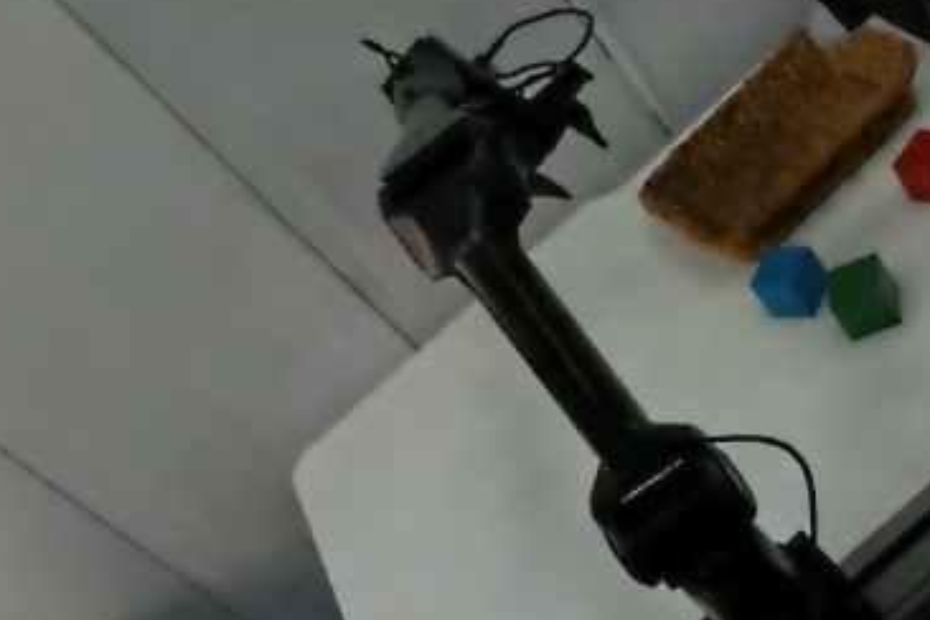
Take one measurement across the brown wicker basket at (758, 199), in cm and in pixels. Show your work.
True span ≈ 29.6 cm
Edge pixels: (684, 238), (894, 35)
Span in the image = √((894 - 684)² + (238 - 35)²) = 292 px
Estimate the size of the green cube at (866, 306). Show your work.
True span ≈ 6.8 cm
Edge pixels: (851, 262), (876, 332)
Span in the image = √((876 - 851)² + (332 - 262)²) = 74 px
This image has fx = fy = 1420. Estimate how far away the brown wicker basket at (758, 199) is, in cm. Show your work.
Depth = focal length × true span / span in the image = 1420 × 29.6 / 292 = 143.9 cm
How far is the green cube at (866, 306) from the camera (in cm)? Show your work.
Depth = focal length × true span / span in the image = 1420 × 6.8 / 74 = 130.5 cm
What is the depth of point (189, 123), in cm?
150.4
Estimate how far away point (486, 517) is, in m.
1.453
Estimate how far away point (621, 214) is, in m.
1.661
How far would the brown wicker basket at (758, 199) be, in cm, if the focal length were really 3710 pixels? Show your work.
Depth = focal length × true span / span in the image = 3710 × 29.6 / 292 = 376.1 cm
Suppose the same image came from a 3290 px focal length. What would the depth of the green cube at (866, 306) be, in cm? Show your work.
Depth = focal length × true span / span in the image = 3290 × 6.8 / 74 = 302.3 cm
